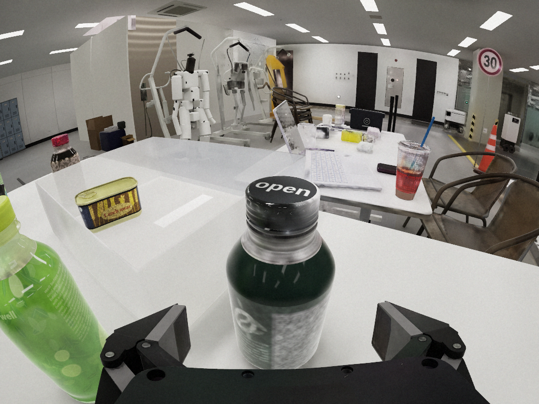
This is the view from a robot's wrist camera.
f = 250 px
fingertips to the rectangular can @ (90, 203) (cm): 30.3
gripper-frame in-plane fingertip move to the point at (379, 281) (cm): right 11.0 and down 2.2
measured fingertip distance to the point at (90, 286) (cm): 22.6
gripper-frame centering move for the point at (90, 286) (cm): left 20.7 and down 3.2
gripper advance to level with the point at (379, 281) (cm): 10.5
